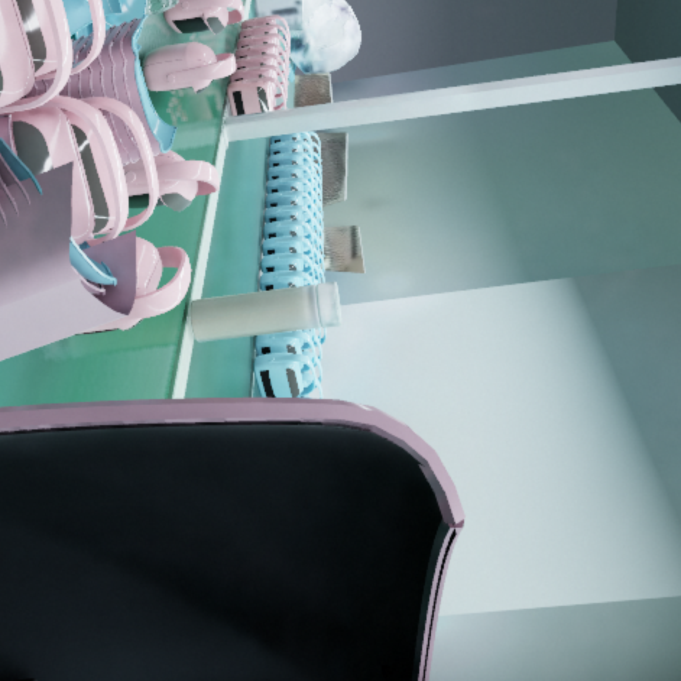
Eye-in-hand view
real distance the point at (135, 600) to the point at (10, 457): 34 mm
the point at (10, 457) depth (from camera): 92 mm
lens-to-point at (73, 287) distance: 460 mm
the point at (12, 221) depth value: 452 mm
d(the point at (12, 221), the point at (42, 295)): 45 mm
